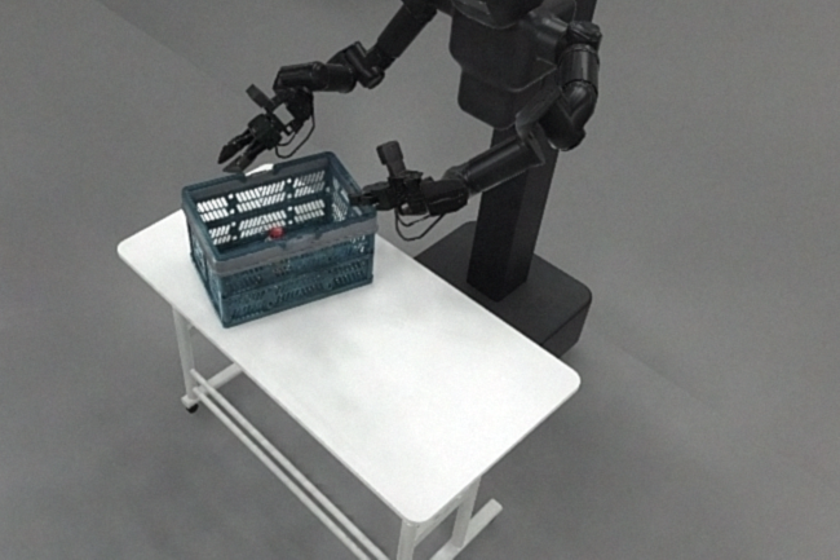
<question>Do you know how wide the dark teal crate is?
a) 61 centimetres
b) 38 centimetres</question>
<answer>b</answer>
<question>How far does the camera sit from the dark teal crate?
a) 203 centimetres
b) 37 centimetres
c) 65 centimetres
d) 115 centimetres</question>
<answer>a</answer>
